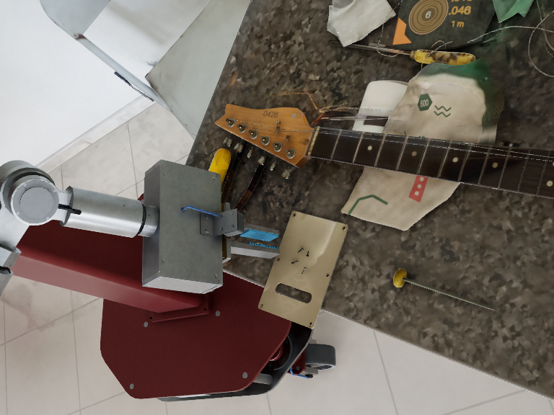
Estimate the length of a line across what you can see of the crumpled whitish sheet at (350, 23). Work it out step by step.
True span: about 8.1 cm
Edge pixels: (327, 23), (383, 23)
Apparent span = 383 - 327 = 56 px
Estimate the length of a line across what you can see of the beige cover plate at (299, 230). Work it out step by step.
True span: about 13.8 cm
Edge pixels: (285, 318), (320, 217)
Apparent span = sqrt((320 - 285)^2 + (318 - 217)^2) = 107 px
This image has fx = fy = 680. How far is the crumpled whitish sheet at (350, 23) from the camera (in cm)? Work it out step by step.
Depth = focal length * true span / apparent span = 680 * 8.1 / 56 = 98.4 cm
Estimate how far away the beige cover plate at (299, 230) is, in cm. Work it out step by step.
Depth = focal length * true span / apparent span = 680 * 13.8 / 107 = 87.7 cm
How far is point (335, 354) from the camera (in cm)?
166.9
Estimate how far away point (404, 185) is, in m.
0.834
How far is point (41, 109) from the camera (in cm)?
219.0
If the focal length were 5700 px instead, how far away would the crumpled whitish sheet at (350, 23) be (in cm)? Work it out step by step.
Depth = focal length * true span / apparent span = 5700 * 8.1 / 56 = 824.5 cm
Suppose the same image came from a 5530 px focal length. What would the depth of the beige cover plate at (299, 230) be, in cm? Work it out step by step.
Depth = focal length * true span / apparent span = 5530 * 13.8 / 107 = 713.2 cm
